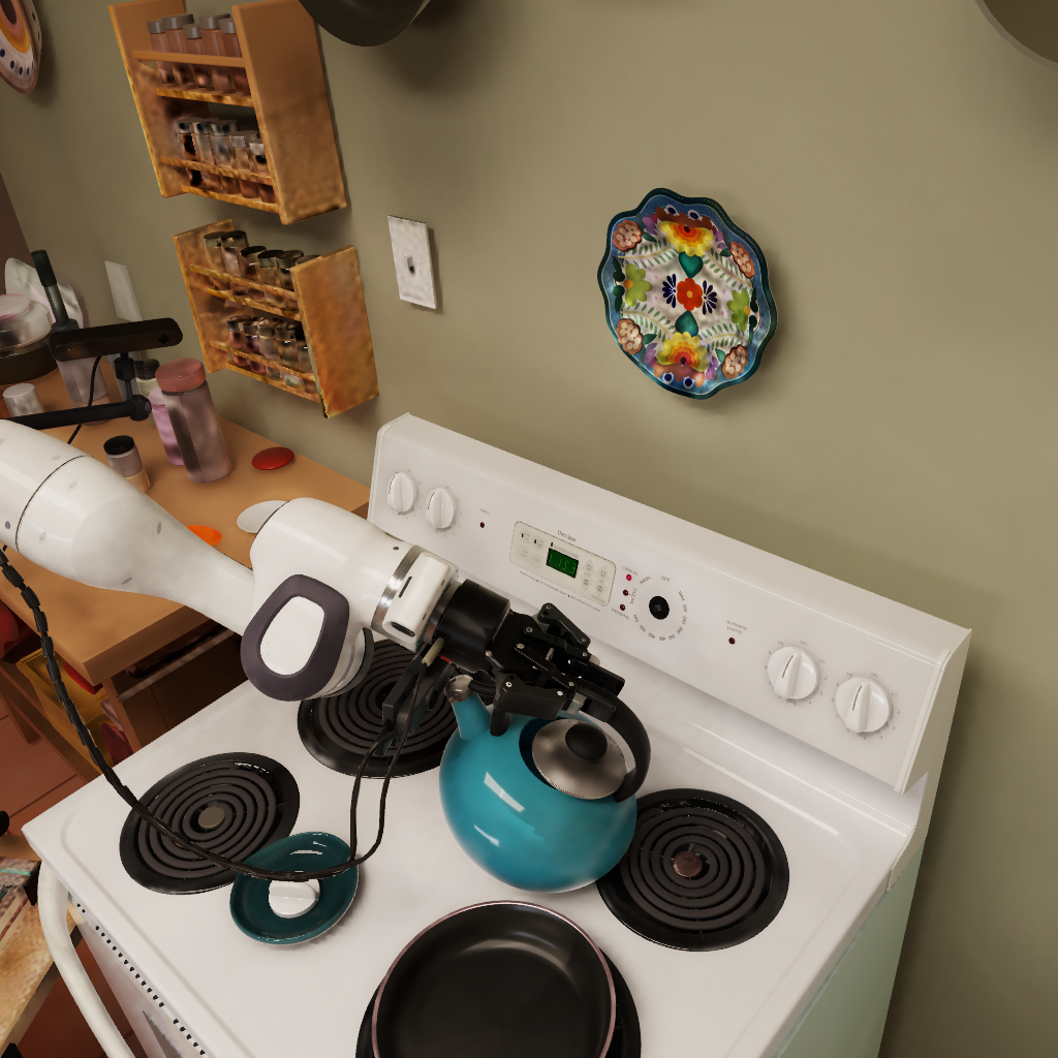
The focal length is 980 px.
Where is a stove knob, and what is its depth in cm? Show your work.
Location: (786, 670)
Endpoints: (792, 646), (792, 698)
Apparent size = 698 - 646 = 52 px
Actual size ≈ 5.0 cm
Distance from the camera = focal length · actual size / apparent size = 980 · 5.0 / 52 = 94.2 cm
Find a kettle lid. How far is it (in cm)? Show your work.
Location: (583, 768)
Endpoints: (534, 736), (622, 780)
Apparent size = √((622 - 534)² + (780 - 736)²) = 98 px
Actual size ≈ 9.4 cm
Distance from the camera = focal length · actual size / apparent size = 980 · 9.4 / 98 = 94.0 cm
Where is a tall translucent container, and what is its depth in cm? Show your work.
Location: (186, 407)
Endpoints: (176, 359), (211, 482)
Apparent size = √((211 - 176)² + (482 - 359)²) = 128 px
Actual size ≈ 21.6 cm
Distance from the camera = focal length · actual size / apparent size = 980 · 21.6 / 128 = 165.4 cm
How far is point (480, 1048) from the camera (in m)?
0.837
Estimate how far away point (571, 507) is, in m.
1.108
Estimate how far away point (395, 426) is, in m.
1.305
